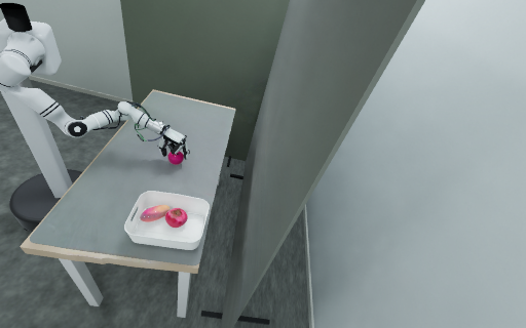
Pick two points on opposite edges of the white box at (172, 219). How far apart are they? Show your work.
True size ≈ 29.6 cm
Endpoints: (129, 214), (204, 224)
Apparent size = sqrt((204 - 129)^2 + (224 - 214)^2) = 76 px
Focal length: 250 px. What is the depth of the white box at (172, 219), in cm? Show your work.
Depth = focal length * true size / apparent size = 250 * 29.6 / 76 = 97.4 cm
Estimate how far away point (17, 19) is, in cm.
94.0
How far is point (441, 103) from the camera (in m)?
0.96
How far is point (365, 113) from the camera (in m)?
1.57
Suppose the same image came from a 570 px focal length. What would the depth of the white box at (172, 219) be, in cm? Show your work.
Depth = focal length * true size / apparent size = 570 * 29.6 / 76 = 222.0 cm
